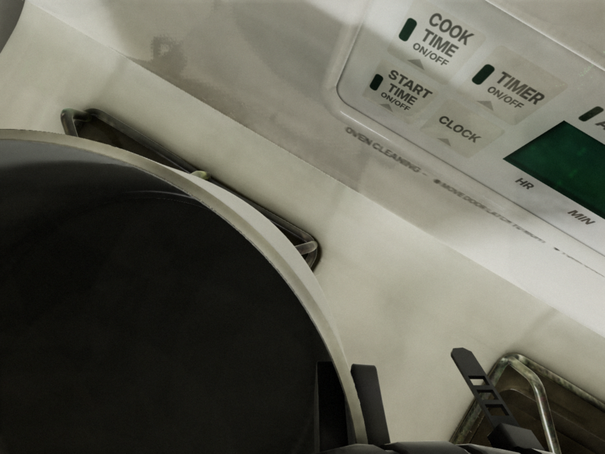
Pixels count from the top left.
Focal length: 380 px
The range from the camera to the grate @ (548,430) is 27.3 cm.
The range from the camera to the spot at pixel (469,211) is 13.6 cm.
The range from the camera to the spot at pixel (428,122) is 11.2 cm.
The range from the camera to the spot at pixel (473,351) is 30.8 cm.
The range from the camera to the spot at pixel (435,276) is 30.7 cm.
